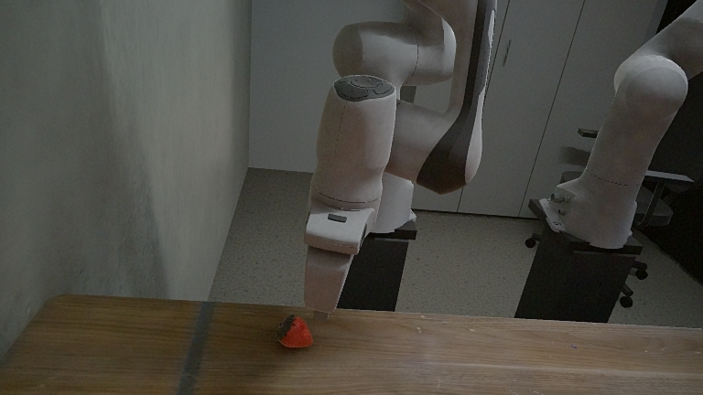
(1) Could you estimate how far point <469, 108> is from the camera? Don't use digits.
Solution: Fifty-eight centimetres
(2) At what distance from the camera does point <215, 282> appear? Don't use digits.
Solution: Two hundred twenty-two centimetres
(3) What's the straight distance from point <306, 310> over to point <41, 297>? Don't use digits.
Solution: Thirty-seven centimetres
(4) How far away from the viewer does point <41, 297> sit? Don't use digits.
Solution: Seventy centimetres
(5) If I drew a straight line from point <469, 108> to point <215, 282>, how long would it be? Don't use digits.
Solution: One hundred eighty-six centimetres
